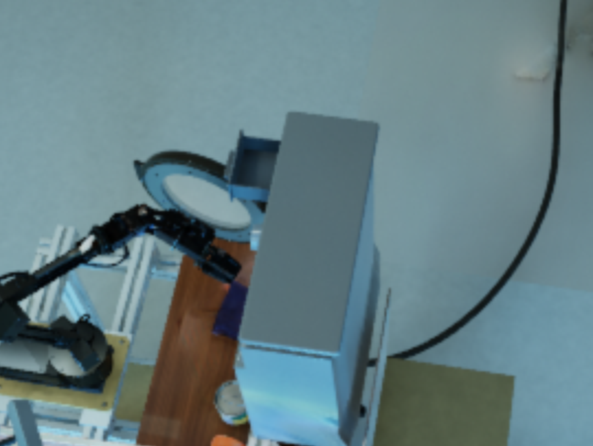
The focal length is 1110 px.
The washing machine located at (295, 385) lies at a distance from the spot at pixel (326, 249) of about 0.2 m.
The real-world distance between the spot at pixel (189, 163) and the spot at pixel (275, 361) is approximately 0.4 m.
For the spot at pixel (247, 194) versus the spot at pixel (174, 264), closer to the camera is the spot at pixel (247, 194).
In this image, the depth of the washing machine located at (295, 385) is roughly 1.6 m.
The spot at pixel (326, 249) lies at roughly 1.6 m from the camera.
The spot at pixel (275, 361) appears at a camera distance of 1.6 m.
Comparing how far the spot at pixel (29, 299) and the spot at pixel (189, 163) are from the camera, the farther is the spot at pixel (29, 299).
